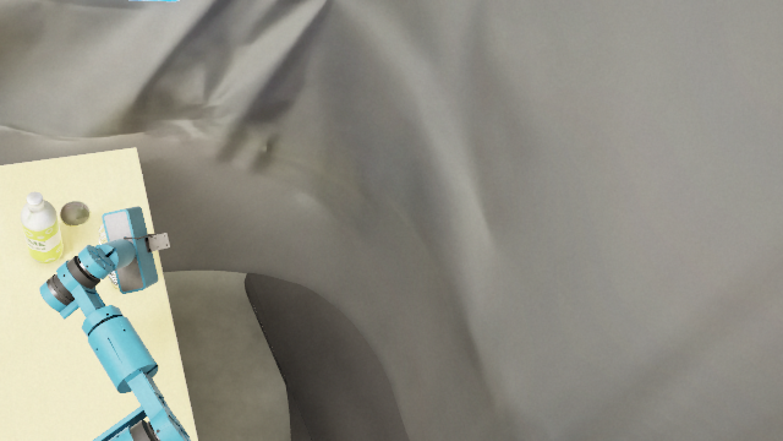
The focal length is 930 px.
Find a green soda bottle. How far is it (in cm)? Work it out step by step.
Location: (45, 241)
Edge pixels: (24, 236), (59, 229)
Apparent size = sqrt((59 - 24)^2 + (236 - 229)^2) = 36 px
Physical size ≈ 6.6 cm
Depth = focal length * physical size / apparent size = 930 * 6.6 / 36 = 170.5 cm
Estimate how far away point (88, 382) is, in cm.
173.9
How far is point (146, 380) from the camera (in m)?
1.348
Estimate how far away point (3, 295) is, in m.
1.796
